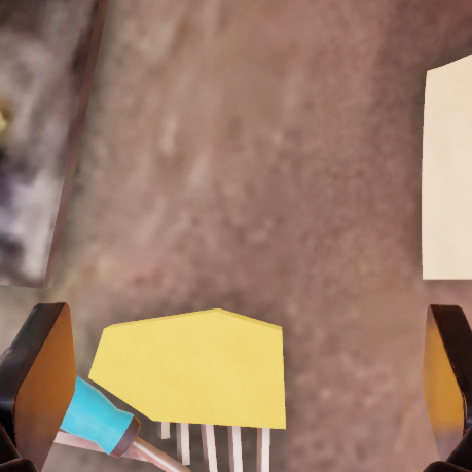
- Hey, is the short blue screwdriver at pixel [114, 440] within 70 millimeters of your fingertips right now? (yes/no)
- No.
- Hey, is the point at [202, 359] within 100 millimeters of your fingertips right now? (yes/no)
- No.
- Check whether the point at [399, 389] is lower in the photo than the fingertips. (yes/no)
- Yes.
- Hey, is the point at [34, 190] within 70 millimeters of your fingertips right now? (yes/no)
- No.
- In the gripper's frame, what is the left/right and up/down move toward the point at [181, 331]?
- Left 31 millimeters and down 67 millimeters.
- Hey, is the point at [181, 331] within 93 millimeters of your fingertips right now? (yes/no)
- No.
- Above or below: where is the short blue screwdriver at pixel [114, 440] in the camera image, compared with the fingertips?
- Below.
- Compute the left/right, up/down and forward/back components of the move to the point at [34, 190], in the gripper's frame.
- Left 86 millimeters, down 16 millimeters and forward 130 millimeters.
